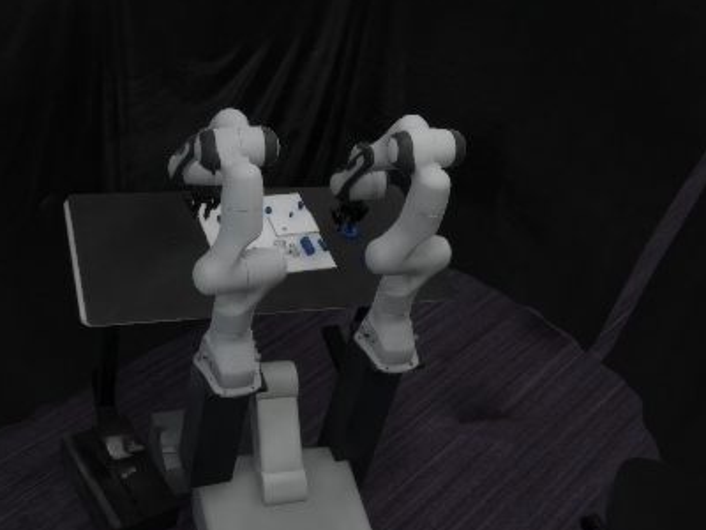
In camera coordinates, the black box seen at (127, 509) has a depth of 3.16 metres.
The range from the camera to pixel (304, 218) is 3.40 metres.
For pixel (196, 474) versus pixel (225, 205), the deeper object is pixel (196, 474).
Looking through the camera, pixel (426, 232) is about 2.72 metres away.
Measured from the camera, pixel (157, 257) is 3.13 metres away.
From the lens, pixel (154, 241) is about 3.18 metres away.
The distance from pixel (235, 407) to the black box seen at (127, 509) is 0.56 metres.
